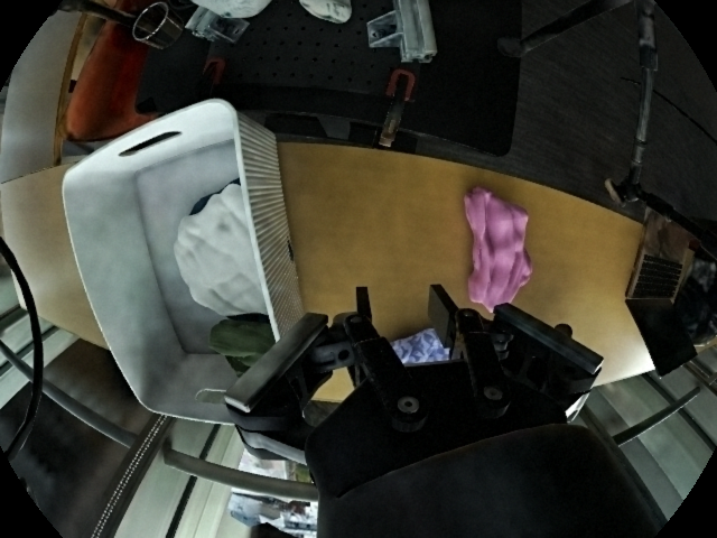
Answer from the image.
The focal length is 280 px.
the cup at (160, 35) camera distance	22.5 cm
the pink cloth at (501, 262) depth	34.1 cm
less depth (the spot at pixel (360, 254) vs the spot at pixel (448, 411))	the spot at pixel (448, 411)
